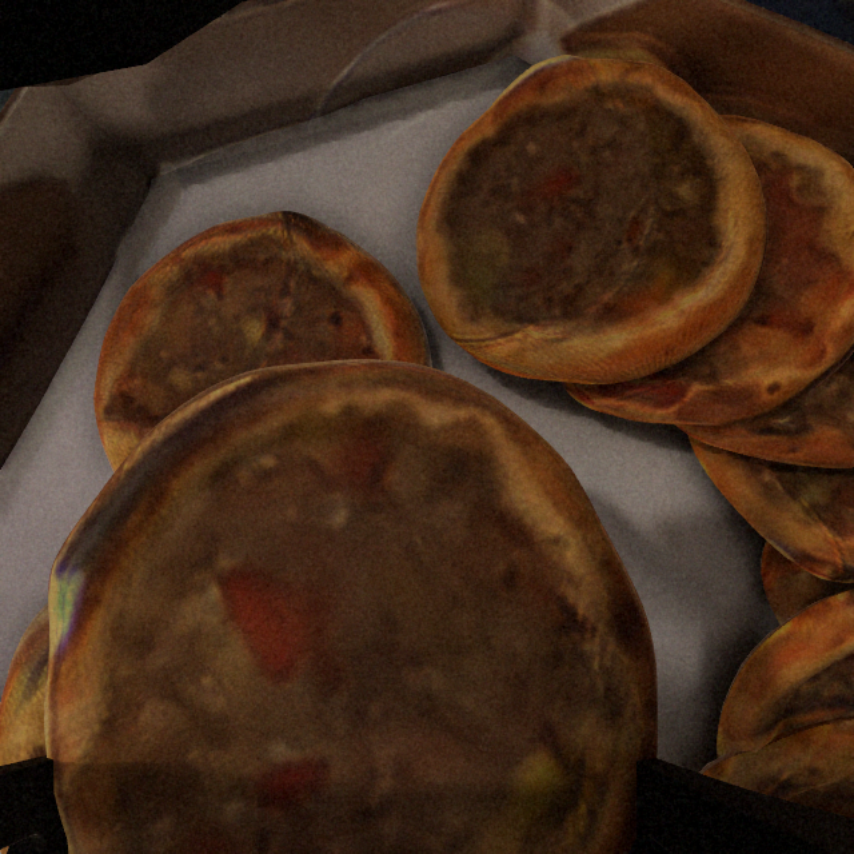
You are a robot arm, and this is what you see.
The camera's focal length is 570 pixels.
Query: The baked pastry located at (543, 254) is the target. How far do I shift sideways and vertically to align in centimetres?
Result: right: 4.8 and up: 11.5
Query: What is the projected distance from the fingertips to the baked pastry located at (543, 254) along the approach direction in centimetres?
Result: 6.7
